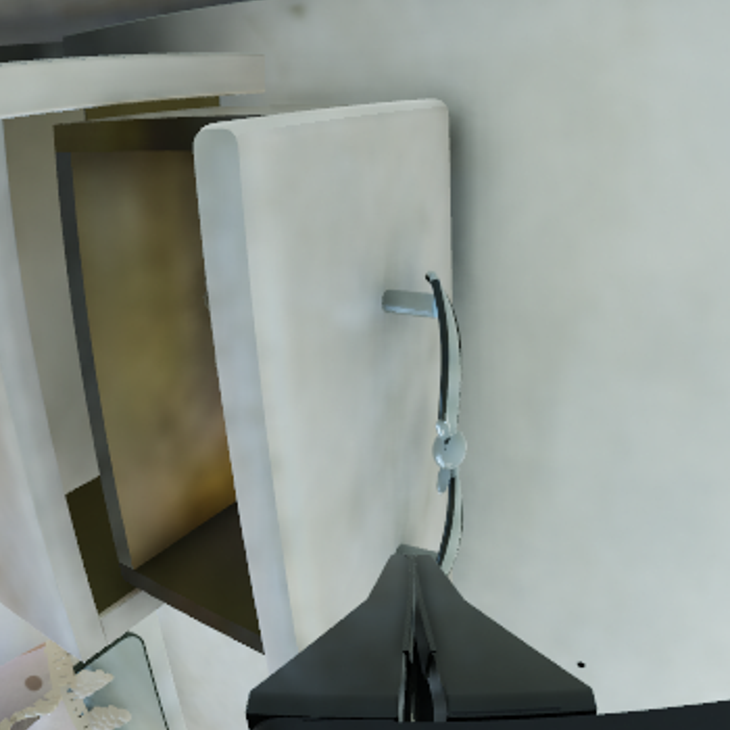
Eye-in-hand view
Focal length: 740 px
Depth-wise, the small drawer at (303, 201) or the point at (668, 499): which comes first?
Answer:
The small drawer at (303, 201).
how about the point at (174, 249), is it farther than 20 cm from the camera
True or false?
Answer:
True.
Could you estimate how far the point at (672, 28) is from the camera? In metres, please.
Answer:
0.195 m.
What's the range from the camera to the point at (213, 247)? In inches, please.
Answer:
6.0 in.
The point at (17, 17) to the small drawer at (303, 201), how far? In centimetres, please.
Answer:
25.9 cm.
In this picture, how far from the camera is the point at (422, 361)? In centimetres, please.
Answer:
24.4 cm.
